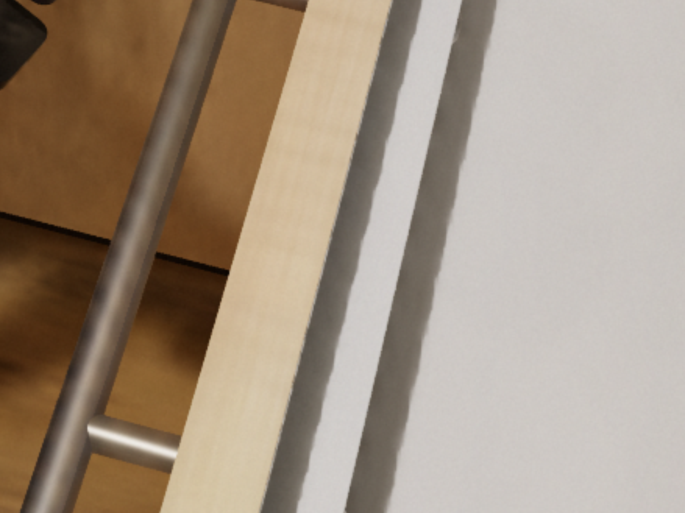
**Check if point x=191, y=259 is closer to camera than point x=645, y=468.**
No

**Check if point x=292, y=256 is closer to camera than point x=230, y=191.**
Yes

**Check if point x=634, y=60 is closer to camera than point x=205, y=156.**
Yes

